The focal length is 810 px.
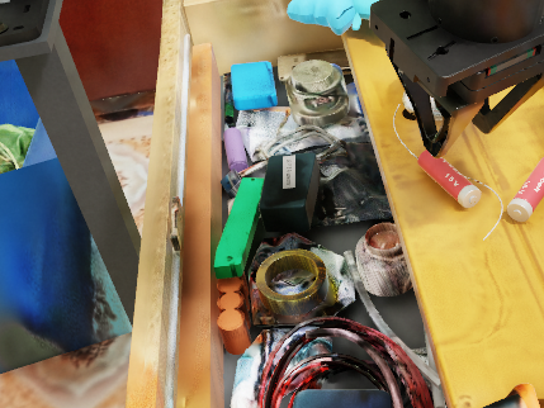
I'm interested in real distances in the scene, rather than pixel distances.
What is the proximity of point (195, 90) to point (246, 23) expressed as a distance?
0.11 m

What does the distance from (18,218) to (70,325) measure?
0.884ft

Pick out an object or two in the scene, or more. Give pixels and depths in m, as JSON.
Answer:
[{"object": "black adapter", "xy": [284, 175], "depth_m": 0.689}, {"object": "blue power bank", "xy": [247, 90], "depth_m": 0.823}]

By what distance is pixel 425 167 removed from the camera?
0.52 metres

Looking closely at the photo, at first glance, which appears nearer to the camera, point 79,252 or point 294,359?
point 294,359

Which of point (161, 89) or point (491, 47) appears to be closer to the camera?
point (491, 47)

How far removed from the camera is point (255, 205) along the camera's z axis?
0.69m

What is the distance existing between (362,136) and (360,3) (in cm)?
16.4

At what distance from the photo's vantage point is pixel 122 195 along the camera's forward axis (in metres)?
1.00

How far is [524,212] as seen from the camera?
0.48 meters

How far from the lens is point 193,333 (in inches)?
22.72

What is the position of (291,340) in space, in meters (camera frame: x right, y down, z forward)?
(0.014, 0.103, 0.611)

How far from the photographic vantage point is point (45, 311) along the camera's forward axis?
51.72 inches

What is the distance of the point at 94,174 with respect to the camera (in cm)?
93.4

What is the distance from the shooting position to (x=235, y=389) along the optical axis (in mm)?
577

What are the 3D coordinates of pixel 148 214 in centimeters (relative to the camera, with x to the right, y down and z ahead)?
(-9.2, 0.8, 60.6)

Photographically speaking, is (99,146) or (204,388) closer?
(204,388)

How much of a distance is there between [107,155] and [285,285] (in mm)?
405
